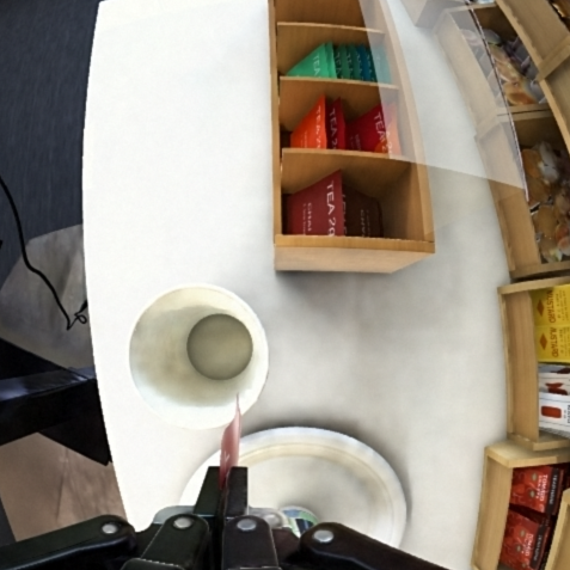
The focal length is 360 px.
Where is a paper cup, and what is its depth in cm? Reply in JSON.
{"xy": [202, 351], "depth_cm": 31.5}
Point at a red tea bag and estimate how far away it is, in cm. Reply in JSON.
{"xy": [230, 435], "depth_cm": 12.0}
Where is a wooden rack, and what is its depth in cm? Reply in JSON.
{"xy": [518, 322], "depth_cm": 28.3}
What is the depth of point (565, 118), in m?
0.167
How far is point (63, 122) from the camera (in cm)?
118.8
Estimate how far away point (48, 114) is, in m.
1.190
